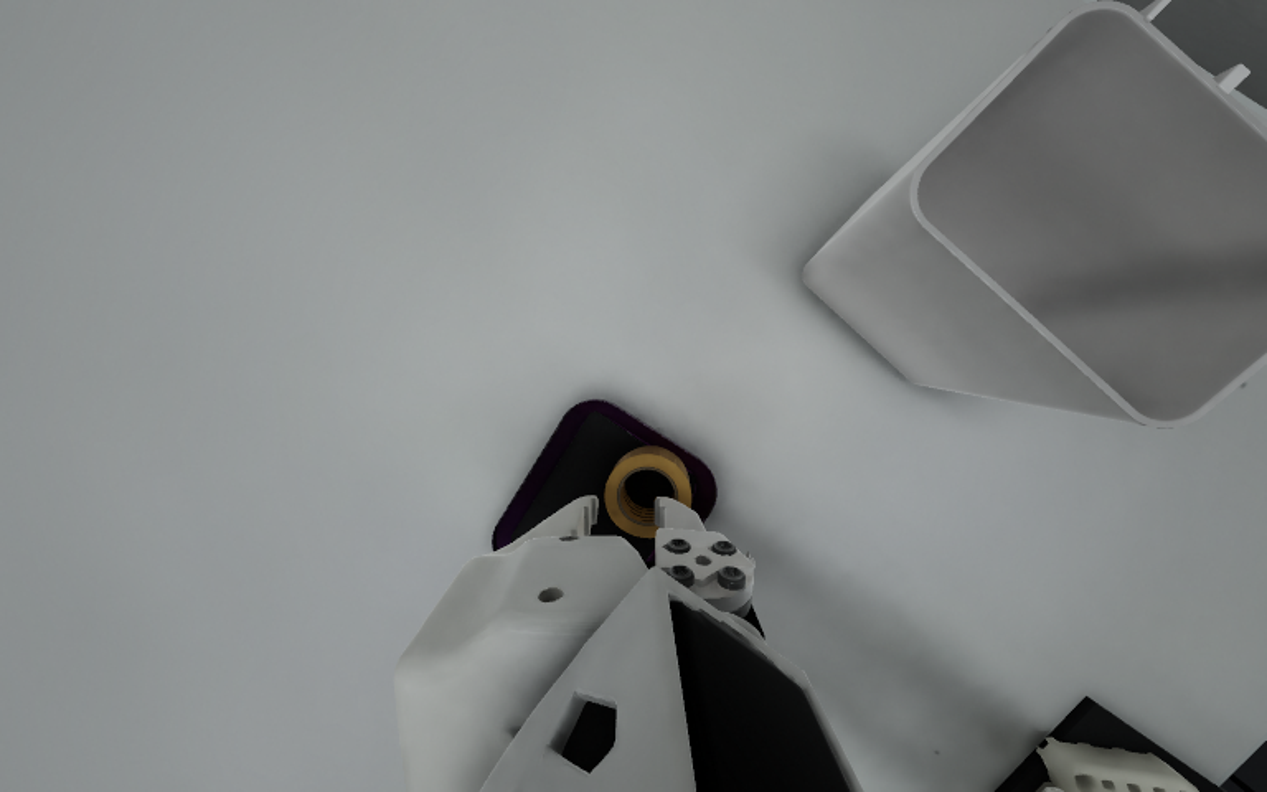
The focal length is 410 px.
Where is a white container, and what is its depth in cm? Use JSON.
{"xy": [982, 236], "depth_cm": 17.1}
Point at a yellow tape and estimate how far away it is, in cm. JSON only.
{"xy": [616, 495], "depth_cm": 19.7}
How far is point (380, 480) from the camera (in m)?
0.231
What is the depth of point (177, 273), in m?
0.231
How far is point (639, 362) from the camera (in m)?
0.212
